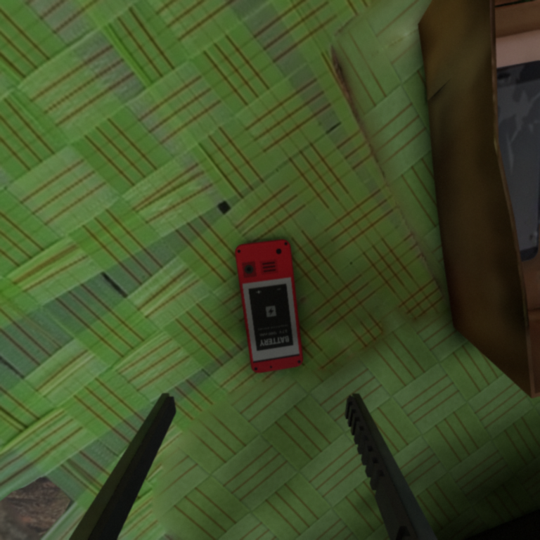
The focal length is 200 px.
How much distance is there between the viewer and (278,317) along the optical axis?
0.550 feet

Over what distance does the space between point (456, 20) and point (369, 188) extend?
0.111 meters

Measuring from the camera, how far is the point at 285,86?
162mm

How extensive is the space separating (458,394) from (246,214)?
0.917ft

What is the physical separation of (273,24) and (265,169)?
4.32 inches

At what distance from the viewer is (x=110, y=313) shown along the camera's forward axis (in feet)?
0.554

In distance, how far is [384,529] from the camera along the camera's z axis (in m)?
0.214

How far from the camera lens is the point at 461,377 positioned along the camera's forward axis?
0.203 m

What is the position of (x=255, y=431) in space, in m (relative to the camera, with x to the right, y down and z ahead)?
(-0.014, 0.155, 0.190)

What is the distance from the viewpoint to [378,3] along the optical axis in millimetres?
161

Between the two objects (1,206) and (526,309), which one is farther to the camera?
(1,206)

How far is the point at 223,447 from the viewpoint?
7.46 inches

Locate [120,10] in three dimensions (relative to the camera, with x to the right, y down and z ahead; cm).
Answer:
(-11.1, -19.3, 14.7)

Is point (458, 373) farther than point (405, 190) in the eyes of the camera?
Yes

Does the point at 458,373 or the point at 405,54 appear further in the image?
the point at 458,373

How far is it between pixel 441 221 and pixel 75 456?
0.386 metres

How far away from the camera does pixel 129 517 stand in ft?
0.599

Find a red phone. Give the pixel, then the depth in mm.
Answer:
(257, 290), 164 mm
